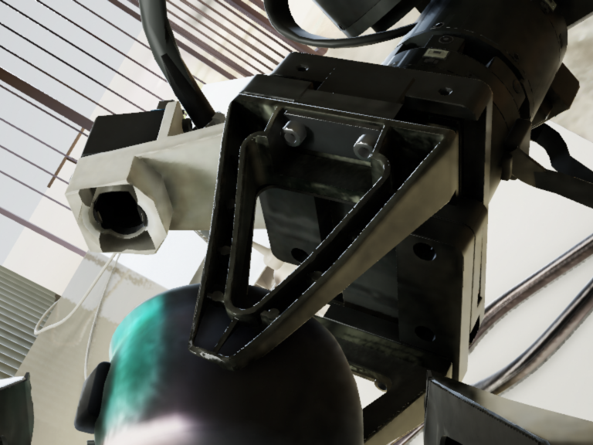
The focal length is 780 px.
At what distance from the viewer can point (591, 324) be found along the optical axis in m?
0.411

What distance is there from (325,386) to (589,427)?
0.215 ft

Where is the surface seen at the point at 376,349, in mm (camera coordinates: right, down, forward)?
(26, 41, 256)

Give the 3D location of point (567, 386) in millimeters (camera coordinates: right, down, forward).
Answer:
(137, 83, 403)

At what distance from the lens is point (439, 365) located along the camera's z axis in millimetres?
249

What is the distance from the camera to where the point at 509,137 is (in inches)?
10.15

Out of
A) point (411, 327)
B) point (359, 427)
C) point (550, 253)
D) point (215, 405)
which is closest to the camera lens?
point (215, 405)

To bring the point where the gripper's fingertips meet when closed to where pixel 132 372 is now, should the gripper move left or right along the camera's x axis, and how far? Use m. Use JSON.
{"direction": "left", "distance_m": 0.021}

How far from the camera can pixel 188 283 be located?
0.840 meters

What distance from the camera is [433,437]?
175 millimetres

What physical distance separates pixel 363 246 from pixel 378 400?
0.077 meters

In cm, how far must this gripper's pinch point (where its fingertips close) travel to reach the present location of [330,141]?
7.1

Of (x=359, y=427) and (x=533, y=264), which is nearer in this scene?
(x=359, y=427)

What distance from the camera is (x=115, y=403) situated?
0.575ft

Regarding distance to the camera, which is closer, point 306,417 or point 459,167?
point 306,417

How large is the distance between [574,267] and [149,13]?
0.280 meters

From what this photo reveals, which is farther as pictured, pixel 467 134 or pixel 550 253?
pixel 550 253

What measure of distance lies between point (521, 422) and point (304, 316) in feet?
0.198

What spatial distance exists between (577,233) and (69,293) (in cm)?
115.5

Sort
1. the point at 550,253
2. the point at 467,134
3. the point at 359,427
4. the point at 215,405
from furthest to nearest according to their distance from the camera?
the point at 550,253 > the point at 467,134 > the point at 359,427 > the point at 215,405

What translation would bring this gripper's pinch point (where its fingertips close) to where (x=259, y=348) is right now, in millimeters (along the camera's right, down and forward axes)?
(9, -15, -16)

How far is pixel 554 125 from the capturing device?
0.526m

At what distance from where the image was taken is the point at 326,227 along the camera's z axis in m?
0.246

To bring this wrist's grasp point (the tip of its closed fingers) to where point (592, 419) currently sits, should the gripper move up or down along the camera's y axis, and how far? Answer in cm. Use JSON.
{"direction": "down", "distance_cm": 5.1}

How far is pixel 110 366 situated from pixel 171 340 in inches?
0.83

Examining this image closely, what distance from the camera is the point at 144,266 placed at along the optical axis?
1052 millimetres

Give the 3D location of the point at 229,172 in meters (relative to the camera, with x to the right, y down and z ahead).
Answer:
(-0.018, -0.013, 0.207)
